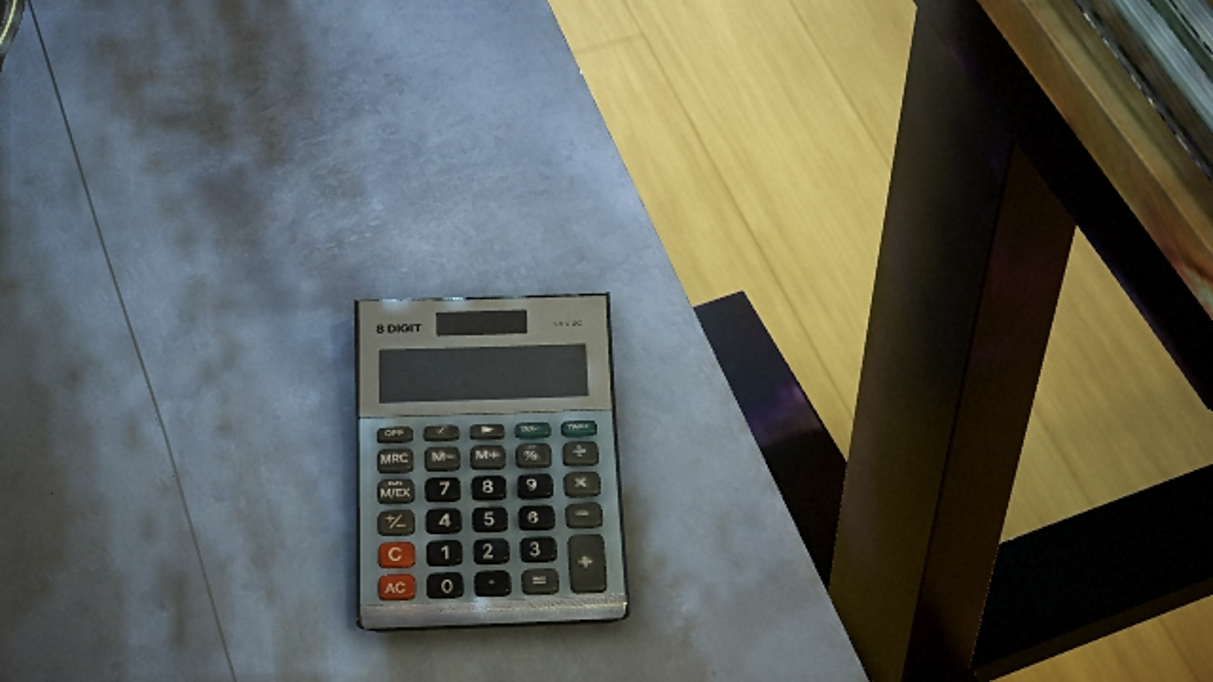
1. Does a 6 centimeters opening suffice to grasp the grey calculator across its width? (yes/no)
No
2. what depth is the grey calculator at
Reply in plain English.
It's roughly 98.8 centimeters from the lens.
